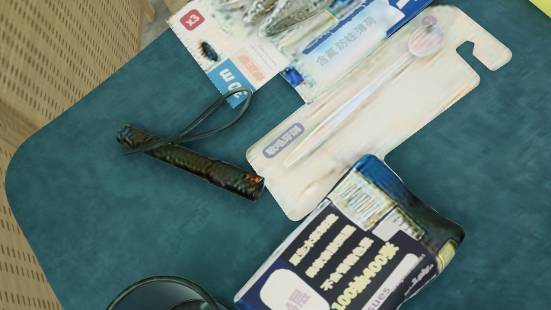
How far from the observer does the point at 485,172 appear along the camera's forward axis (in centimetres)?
45.1

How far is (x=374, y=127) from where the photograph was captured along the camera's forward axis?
0.48 metres

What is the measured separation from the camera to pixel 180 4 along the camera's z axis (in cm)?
145.8

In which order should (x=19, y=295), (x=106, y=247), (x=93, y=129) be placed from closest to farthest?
(x=106, y=247) < (x=93, y=129) < (x=19, y=295)

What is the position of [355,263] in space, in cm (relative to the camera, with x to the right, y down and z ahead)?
(5.6, 7.7, 39.4)

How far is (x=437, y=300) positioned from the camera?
1.392 ft

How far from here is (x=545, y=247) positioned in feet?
1.39

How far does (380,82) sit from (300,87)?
70 mm

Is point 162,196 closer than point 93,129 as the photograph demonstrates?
Yes

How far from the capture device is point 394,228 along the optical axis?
0.40 m

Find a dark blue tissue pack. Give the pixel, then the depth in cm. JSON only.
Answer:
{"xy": [367, 276], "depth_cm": 38.9}

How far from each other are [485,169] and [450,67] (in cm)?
9.5

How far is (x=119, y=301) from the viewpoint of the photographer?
14.34 inches

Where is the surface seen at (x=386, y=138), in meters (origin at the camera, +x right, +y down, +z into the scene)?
(0.094, -0.014, 0.472)

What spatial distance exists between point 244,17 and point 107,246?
240 mm

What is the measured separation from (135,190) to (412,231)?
24.6 cm

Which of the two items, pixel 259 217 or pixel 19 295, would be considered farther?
pixel 19 295

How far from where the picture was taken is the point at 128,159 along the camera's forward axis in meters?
0.51

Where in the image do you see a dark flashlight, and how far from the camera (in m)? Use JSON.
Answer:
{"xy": [205, 168], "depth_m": 0.469}
